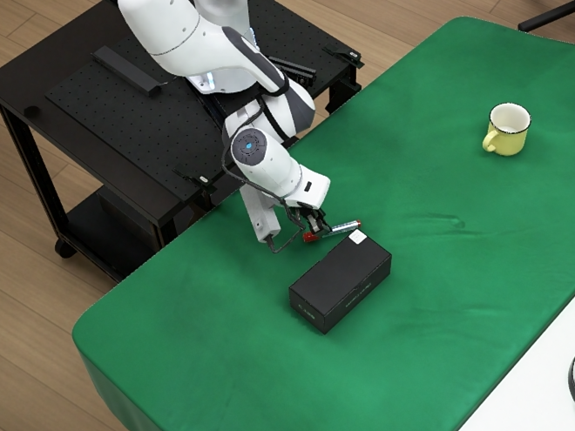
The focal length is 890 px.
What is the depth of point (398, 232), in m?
1.94
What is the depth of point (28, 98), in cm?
208.8
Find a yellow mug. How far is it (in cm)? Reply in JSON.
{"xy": [509, 123], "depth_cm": 208.6}
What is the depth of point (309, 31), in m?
2.22
